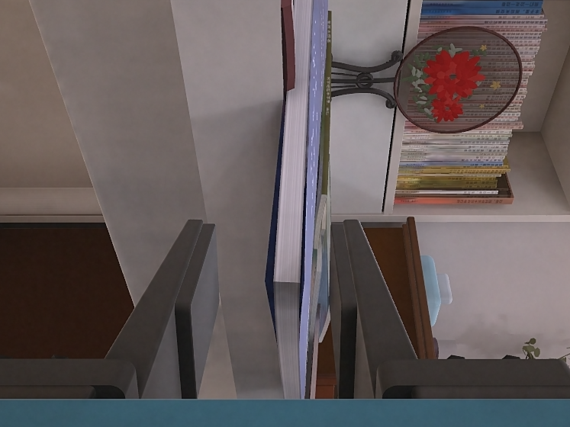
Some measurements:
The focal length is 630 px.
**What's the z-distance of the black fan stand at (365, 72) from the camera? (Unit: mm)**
about 1109mm

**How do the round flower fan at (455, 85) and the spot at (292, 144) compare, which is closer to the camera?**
the spot at (292, 144)

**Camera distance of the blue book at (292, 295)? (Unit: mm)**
about 156mm

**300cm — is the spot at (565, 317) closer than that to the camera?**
yes

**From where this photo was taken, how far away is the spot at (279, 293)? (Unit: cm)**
about 15.5cm

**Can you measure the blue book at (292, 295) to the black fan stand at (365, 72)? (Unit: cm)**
about 100.0cm

